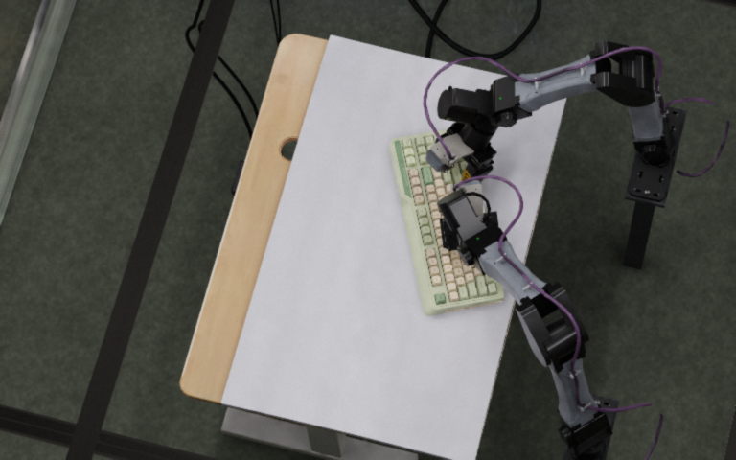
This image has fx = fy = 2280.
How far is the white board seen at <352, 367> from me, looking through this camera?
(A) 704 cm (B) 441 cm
B
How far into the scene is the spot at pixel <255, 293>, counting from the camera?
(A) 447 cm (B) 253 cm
A
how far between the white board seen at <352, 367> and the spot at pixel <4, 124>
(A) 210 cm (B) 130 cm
B
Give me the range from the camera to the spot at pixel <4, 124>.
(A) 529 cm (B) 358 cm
A
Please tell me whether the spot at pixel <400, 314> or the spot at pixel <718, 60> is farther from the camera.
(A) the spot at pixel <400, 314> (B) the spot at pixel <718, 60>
B
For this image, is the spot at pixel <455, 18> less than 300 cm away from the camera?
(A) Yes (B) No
B
